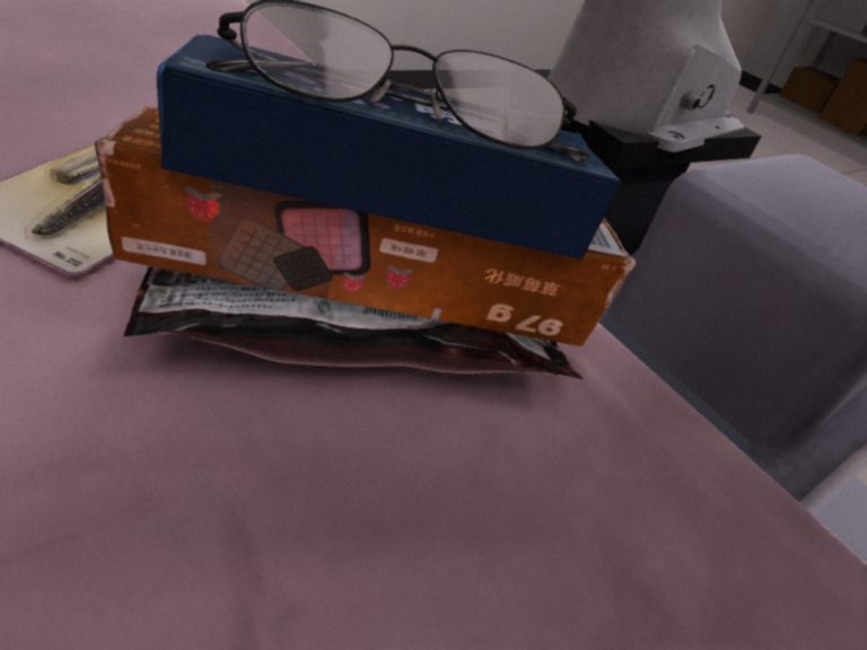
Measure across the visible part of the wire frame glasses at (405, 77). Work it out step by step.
Actual size ≈ 13.1 cm
Opposite edges: (219, 25), (569, 123)
Size in pixels = √((569 - 219)² + (123 - 25)²) = 363 px
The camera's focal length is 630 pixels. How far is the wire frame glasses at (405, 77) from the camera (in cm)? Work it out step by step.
Depth = focal length × actual size / size in pixels = 630 × 13.1 / 363 = 22.7 cm
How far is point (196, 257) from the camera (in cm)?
25.2
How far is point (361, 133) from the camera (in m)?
0.213
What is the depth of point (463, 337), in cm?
28.2
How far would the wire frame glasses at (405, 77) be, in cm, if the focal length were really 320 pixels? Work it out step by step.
Depth = focal length × actual size / size in pixels = 320 × 13.1 / 363 = 11.5 cm
